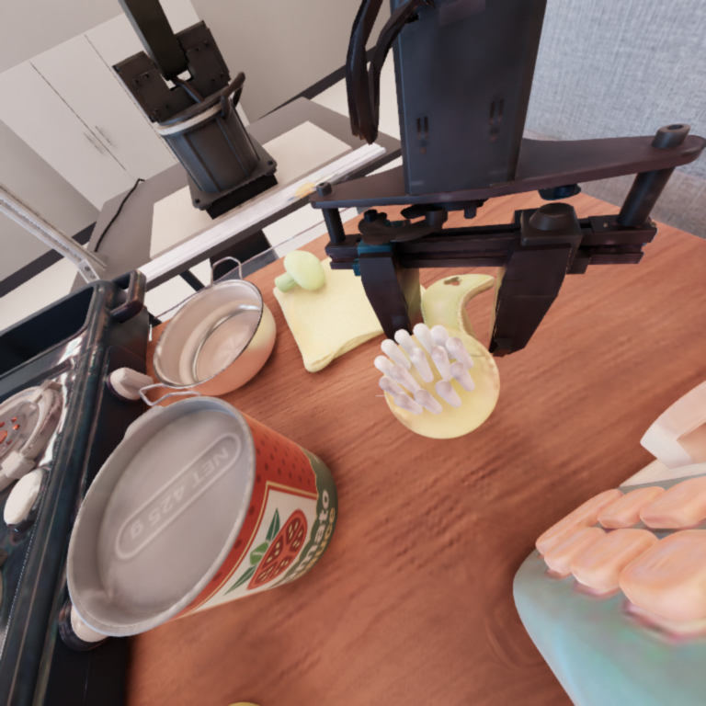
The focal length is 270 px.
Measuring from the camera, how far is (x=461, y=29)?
53 mm

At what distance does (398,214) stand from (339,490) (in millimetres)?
251

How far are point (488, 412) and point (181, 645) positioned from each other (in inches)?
7.14

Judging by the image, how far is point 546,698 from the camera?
9.4 centimetres

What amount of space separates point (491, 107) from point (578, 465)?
0.476ft

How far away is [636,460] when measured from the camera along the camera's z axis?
121 mm

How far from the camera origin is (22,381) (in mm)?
214

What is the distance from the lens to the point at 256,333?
0.191 metres

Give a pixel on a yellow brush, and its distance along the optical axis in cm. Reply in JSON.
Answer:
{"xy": [453, 400], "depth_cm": 8.8}

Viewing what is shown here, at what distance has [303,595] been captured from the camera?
0.128 metres

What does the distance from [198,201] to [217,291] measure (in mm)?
202

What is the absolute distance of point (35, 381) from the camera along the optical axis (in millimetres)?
214

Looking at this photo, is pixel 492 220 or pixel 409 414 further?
pixel 492 220

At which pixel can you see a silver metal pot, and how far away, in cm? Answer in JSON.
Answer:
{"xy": [225, 311], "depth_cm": 25.1}

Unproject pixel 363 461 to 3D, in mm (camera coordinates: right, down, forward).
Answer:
(6, 61, 153)

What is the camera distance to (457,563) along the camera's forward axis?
0.119 meters

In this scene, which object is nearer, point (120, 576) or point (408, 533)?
point (120, 576)

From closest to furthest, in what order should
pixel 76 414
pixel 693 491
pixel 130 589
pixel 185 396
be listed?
pixel 693 491
pixel 130 589
pixel 76 414
pixel 185 396

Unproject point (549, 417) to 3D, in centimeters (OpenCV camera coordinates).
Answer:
(10.1, 3.3, 13.9)

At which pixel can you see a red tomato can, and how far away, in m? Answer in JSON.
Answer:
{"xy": [203, 513], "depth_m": 0.086}

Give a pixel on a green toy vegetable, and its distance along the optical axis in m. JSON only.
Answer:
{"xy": [301, 271], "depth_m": 0.207}
